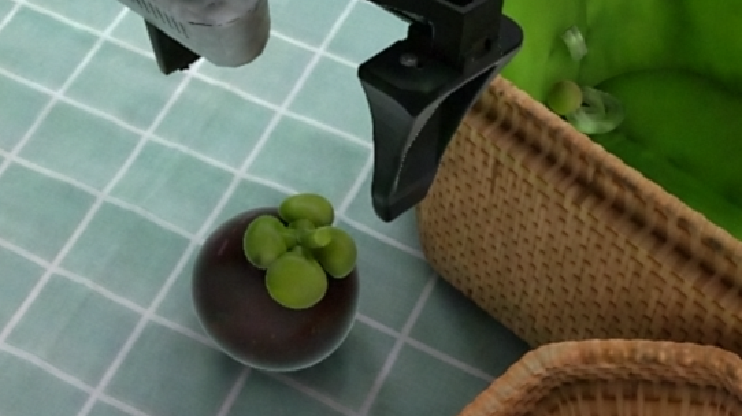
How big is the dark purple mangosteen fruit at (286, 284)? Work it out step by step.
Actual span ~ 6.4 cm
Edges: (195, 314), (356, 262)
Span in the image = sqrt((356 - 195)**2 + (314 - 262)**2) = 169 px
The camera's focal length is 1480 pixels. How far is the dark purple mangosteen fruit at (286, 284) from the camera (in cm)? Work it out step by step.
Distance from the camera = focal length * actual span / span in the image = 1480 * 6.4 / 169 = 56.0 cm
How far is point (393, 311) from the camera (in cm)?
59.1
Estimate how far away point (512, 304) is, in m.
0.56
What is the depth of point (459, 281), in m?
0.59
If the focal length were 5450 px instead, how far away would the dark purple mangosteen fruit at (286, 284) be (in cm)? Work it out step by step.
Distance from the camera = focal length * actual span / span in the image = 5450 * 6.4 / 169 = 206.4 cm
